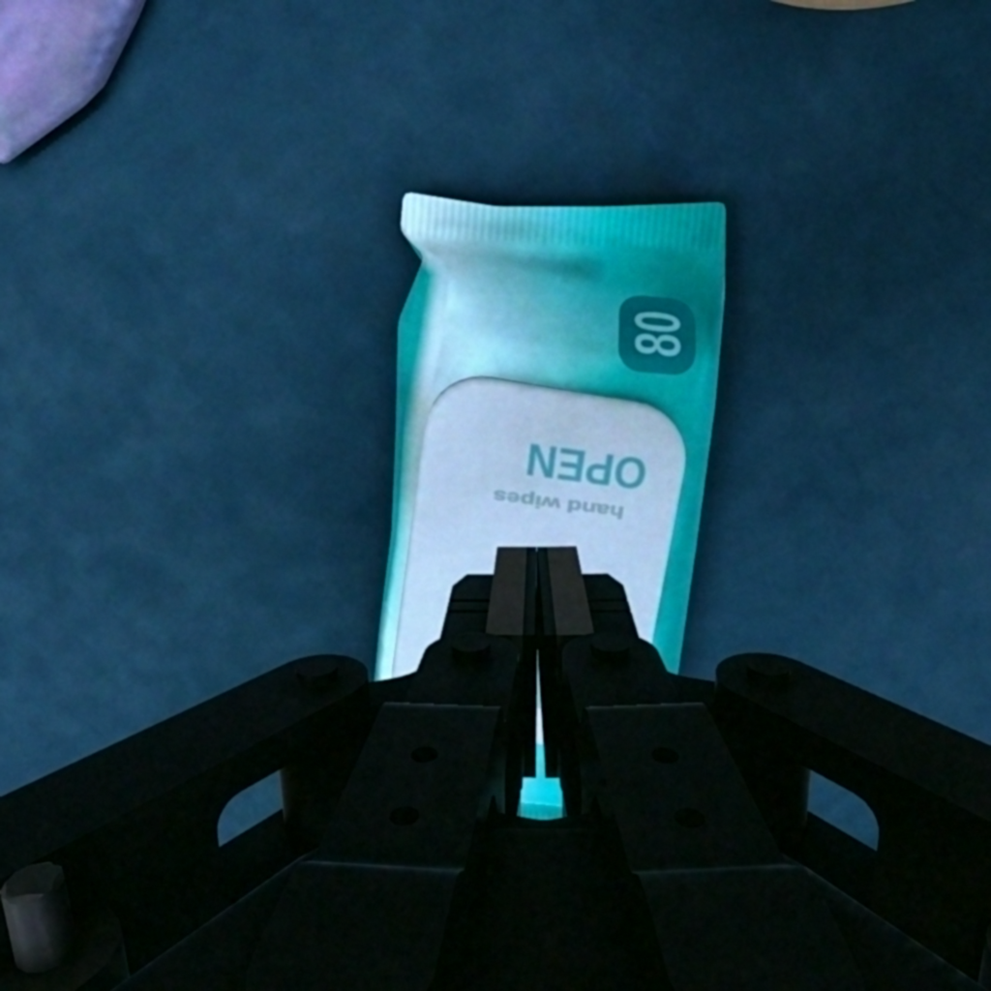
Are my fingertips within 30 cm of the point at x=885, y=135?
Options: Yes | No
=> Yes
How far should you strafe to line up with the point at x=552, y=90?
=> right by 0.4 cm
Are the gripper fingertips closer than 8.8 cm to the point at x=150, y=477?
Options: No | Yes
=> No
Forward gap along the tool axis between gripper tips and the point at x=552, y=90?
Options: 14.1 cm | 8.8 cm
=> 14.1 cm
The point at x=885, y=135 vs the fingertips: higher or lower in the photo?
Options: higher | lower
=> higher
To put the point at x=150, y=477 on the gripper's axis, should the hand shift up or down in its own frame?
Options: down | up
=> down
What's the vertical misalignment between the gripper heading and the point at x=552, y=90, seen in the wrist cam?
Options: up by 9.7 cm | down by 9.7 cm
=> up by 9.7 cm
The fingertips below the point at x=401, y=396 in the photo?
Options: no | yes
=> yes
